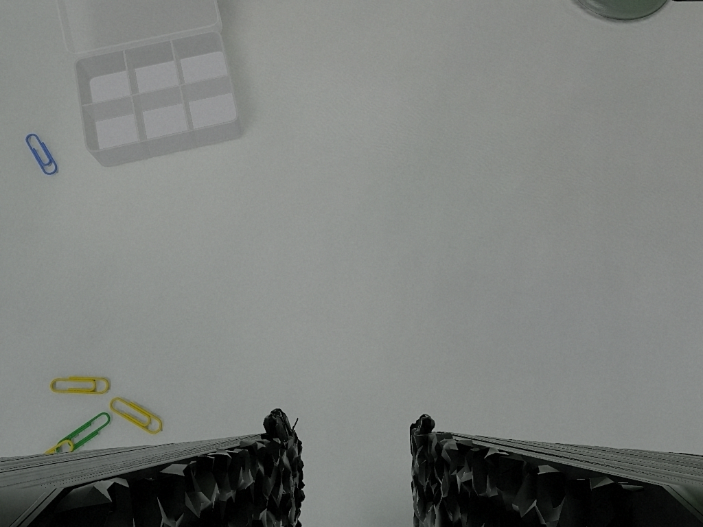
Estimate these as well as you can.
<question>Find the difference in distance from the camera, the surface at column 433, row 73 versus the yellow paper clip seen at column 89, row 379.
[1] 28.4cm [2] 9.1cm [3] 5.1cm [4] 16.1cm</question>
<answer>[3] 5.1cm</answer>
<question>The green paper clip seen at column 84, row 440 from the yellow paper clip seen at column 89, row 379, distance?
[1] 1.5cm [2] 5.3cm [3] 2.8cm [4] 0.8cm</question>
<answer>[3] 2.8cm</answer>
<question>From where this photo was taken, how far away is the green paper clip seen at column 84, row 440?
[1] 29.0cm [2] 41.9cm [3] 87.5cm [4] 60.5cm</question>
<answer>[1] 29.0cm</answer>
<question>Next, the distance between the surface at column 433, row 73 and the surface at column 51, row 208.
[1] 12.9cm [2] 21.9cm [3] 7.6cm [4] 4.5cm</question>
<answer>[2] 21.9cm</answer>
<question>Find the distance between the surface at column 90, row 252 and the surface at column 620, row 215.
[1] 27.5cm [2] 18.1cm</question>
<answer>[1] 27.5cm</answer>
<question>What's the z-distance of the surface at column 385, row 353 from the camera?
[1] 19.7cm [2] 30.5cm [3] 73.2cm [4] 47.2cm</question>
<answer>[2] 30.5cm</answer>
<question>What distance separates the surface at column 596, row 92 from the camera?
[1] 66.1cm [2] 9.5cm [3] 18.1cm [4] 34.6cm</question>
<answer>[4] 34.6cm</answer>
